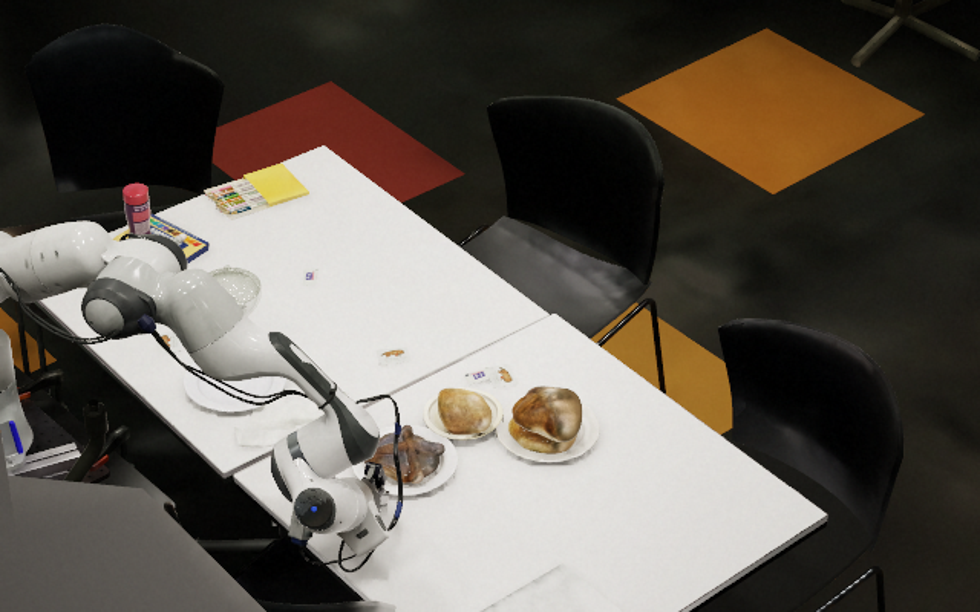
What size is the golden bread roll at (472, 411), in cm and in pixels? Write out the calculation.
Real size ≈ 9.6 cm
Opposite edges: (437, 411), (491, 411)
Size in the image = 491 - 437 = 54 px
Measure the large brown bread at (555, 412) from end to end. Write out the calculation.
Real size ≈ 11.9 cm
Opposite edges: (520, 398), (581, 423)
Size in the image = √((581 - 520)² + (423 - 398)²) = 66 px
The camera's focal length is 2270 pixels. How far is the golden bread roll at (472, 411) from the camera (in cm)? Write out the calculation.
Distance from the camera = focal length × real size / size in the image = 2270 × 9.6 / 54 = 403.6 cm
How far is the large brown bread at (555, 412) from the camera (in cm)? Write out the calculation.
Distance from the camera = focal length × real size / size in the image = 2270 × 11.9 / 66 = 409.3 cm
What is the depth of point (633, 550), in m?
3.864
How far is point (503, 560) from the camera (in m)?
3.840
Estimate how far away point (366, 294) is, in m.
4.435
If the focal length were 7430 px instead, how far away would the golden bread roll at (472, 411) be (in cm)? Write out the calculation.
Distance from the camera = focal length × real size / size in the image = 7430 × 9.6 / 54 = 1320.9 cm
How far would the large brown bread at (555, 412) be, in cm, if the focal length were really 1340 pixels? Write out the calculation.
Distance from the camera = focal length × real size / size in the image = 1340 × 11.9 / 66 = 241.6 cm
